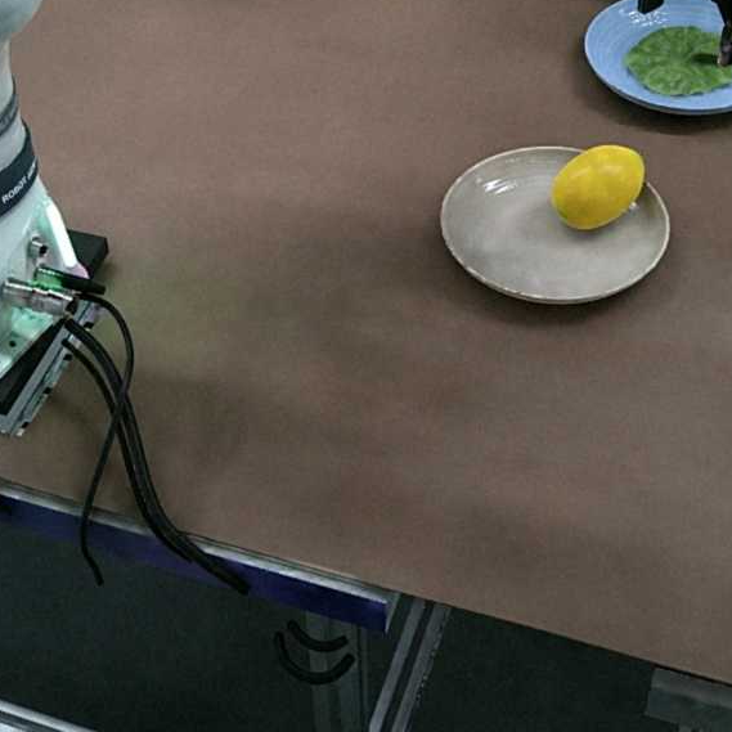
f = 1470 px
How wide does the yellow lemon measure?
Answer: Roughly 9 cm
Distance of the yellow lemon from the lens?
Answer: Roughly 128 cm
